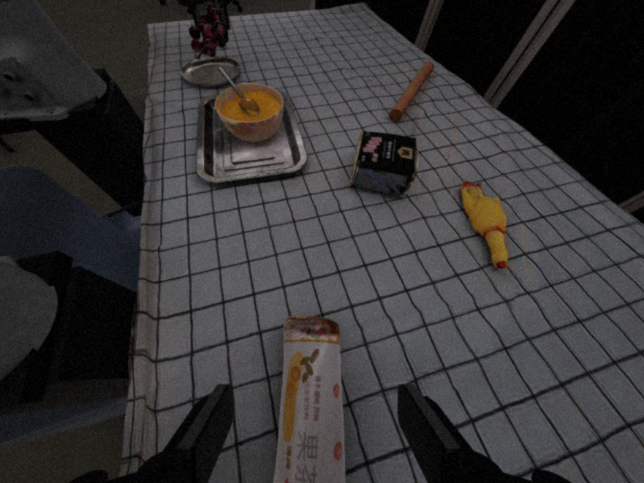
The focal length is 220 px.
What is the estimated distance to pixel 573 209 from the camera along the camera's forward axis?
1.261 feet

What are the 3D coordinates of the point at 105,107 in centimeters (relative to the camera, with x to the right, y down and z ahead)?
(-46.4, -28.4, 45.9)

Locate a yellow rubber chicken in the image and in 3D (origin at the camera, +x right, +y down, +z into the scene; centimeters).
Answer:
(492, 223), at (23.4, -2.2, 32.2)

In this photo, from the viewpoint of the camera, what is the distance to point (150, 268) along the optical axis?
27.8 centimetres

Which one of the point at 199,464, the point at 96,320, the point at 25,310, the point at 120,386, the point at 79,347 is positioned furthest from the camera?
the point at 120,386

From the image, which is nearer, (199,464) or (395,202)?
(199,464)

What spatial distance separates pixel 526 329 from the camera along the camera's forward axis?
0.902 feet

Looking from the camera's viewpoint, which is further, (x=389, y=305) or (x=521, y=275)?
(x=521, y=275)

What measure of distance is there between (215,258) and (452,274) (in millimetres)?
323

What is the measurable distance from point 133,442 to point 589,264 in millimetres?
589

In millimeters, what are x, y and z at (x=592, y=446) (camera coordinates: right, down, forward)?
(259, 199, 218)

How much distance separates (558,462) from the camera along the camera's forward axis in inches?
8.22

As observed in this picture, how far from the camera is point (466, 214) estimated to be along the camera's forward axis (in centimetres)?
36.3

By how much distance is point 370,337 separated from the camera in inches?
9.98

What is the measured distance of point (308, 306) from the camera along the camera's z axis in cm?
26.9

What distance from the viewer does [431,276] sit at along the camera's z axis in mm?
302

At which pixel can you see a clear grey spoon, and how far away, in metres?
[248,101], 0.402 metres

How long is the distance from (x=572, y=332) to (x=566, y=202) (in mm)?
229

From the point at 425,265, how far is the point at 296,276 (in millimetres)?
177

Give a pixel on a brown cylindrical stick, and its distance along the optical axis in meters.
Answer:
(404,101), 0.476 meters
